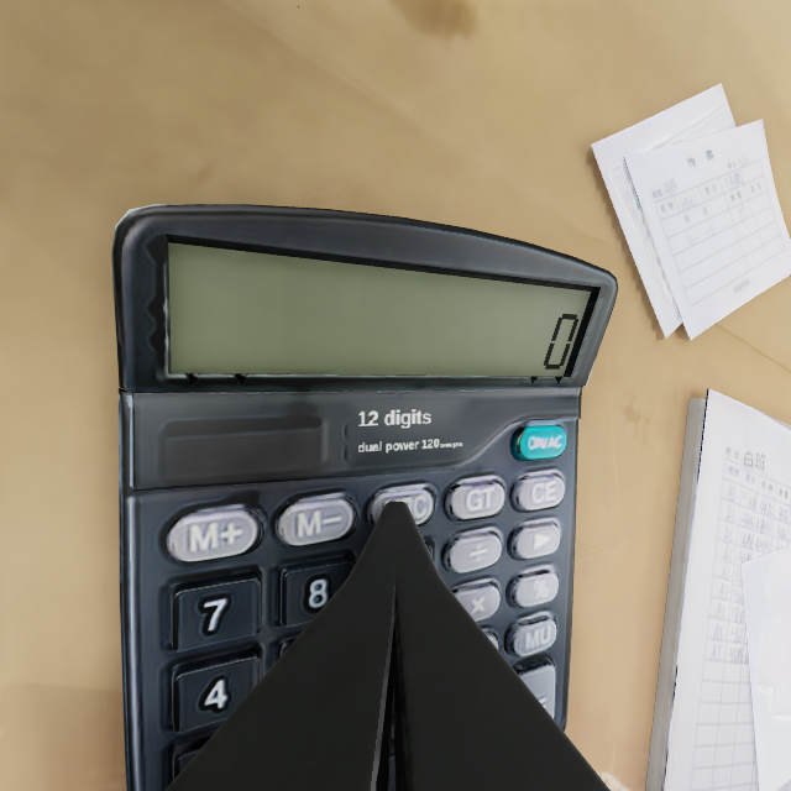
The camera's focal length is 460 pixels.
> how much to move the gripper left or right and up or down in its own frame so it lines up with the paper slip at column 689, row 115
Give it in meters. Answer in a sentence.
To center the paper slip at column 689, row 115 on the tool axis, the gripper moves 0.129 metres right and 0.087 metres up.
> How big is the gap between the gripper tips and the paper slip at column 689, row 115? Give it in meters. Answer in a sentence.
The distance separating the paper slip at column 689, row 115 from the fingertips is 0.225 metres.
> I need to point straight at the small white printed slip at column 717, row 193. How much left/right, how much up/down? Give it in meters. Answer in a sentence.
Pointing the fingers straight at the small white printed slip at column 717, row 193 calls for a shift of 0.146 metres right and 0.056 metres up.
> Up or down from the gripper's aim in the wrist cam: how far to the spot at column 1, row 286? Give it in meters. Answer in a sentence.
To line the gripper up with the spot at column 1, row 286 in its own frame, it must move 0.052 metres up.
